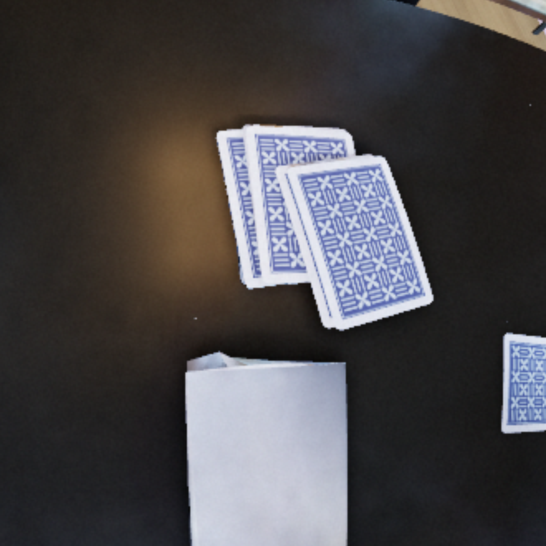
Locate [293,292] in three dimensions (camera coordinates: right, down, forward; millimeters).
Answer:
(11, 10, 231)

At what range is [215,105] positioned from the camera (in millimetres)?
246

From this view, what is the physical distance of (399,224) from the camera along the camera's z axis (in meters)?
0.245

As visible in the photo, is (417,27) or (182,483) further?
(417,27)

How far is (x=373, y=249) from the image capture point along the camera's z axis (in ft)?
0.775

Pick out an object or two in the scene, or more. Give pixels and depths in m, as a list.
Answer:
- blue playing card (536,387): 0.262 m
- blue playing cards (336,210): 0.236 m

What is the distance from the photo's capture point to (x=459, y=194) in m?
0.279

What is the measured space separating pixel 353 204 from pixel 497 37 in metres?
0.268

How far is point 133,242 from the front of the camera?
21.5 centimetres

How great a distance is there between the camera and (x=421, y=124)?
0.934 feet

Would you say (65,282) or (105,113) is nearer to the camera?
(65,282)

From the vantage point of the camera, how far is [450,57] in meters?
0.315

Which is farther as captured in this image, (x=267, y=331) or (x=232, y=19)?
(x=232, y=19)

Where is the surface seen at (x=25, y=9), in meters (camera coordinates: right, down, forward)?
(-0.155, -0.178, 0.230)

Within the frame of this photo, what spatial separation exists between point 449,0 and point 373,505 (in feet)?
6.134

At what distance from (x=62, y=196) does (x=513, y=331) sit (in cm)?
28.2

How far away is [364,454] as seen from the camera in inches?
8.72

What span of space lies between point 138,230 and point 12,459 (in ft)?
0.421
